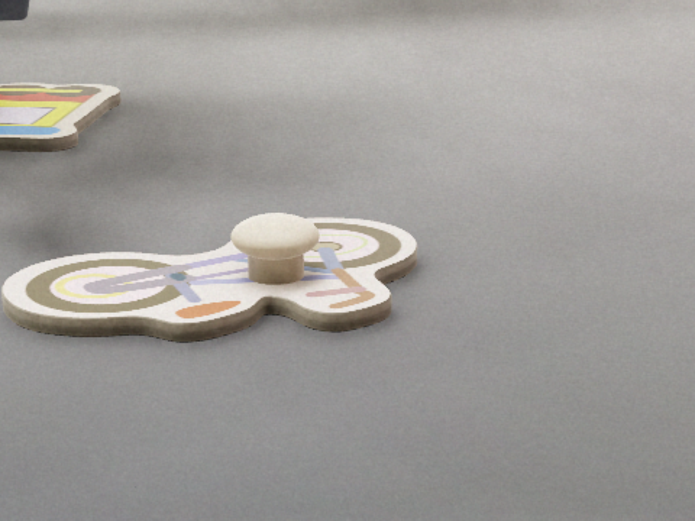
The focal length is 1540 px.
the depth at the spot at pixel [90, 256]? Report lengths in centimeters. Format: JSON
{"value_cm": 25}
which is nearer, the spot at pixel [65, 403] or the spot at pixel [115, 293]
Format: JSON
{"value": "spot at pixel [65, 403]"}
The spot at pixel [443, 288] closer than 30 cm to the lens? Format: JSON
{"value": true}
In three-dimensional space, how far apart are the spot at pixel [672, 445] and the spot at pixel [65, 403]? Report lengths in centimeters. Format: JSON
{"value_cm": 8}
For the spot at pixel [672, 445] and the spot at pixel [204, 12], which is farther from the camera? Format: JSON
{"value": "spot at pixel [204, 12]"}
